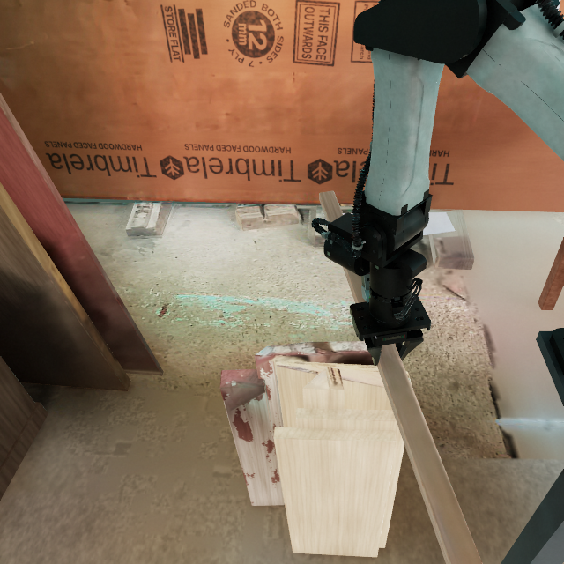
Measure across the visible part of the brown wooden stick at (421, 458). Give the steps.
Real size ≈ 3.7 cm
Edge pixels: (410, 463), (437, 452)
Apparent size = √((437 - 410)² + (463 - 452)²) = 29 px
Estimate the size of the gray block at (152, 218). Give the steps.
Real size ≈ 16.5 cm
Edge pixels: (129, 218), (169, 219)
Apparent size = √((169 - 129)² + (219 - 218)²) = 40 px
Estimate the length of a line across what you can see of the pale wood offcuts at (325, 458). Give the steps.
Real size ≈ 21.3 cm
Edge pixels: (276, 458), (401, 459)
Apparent size = √((401 - 276)² + (459 - 458)²) = 125 px
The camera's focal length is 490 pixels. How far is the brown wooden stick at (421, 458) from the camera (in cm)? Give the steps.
Depth = focal length · real size / apparent size = 490 · 3.7 / 29 = 62.5 cm
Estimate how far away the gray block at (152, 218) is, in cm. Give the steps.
Depth = focal length · real size / apparent size = 490 · 16.5 / 40 = 202.1 cm
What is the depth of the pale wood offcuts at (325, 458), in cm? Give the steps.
Depth = focal length · real size / apparent size = 490 · 21.3 / 125 = 83.5 cm
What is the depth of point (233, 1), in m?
1.578
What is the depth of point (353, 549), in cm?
107.7
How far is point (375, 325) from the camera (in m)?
0.685
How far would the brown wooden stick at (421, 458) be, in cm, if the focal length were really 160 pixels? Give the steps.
Depth = focal length · real size / apparent size = 160 · 3.7 / 29 = 20.4 cm
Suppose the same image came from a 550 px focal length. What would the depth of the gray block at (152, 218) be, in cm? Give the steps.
Depth = focal length · real size / apparent size = 550 · 16.5 / 40 = 226.9 cm
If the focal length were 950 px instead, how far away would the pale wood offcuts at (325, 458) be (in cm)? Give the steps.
Depth = focal length · real size / apparent size = 950 · 21.3 / 125 = 161.9 cm
